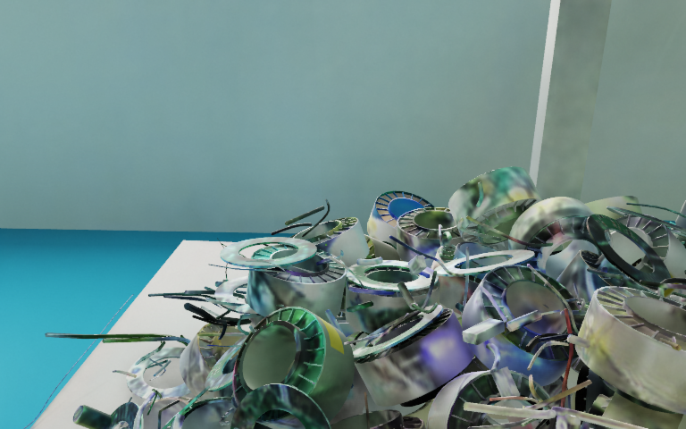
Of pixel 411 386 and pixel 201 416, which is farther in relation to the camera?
pixel 201 416

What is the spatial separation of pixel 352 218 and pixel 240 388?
0.179 m

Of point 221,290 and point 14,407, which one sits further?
point 14,407

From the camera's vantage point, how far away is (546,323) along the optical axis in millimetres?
376

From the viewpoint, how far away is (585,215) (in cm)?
42.1

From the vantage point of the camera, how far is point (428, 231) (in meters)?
0.503

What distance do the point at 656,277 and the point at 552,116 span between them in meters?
0.182

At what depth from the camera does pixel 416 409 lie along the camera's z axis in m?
0.415

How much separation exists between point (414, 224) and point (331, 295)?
14.1 centimetres

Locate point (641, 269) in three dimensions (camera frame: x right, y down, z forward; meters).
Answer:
(0.207, 0.038, 0.431)

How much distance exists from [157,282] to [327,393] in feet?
1.282

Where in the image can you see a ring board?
(355, 271)

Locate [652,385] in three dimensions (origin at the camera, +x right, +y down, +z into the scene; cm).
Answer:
(13.2, 7.3, 26.4)

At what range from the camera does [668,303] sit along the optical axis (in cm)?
30.6

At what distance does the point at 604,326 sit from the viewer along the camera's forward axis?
280 mm

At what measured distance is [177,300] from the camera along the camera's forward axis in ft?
2.092

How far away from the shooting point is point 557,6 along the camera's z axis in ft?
1.650

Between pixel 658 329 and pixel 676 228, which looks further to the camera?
pixel 676 228
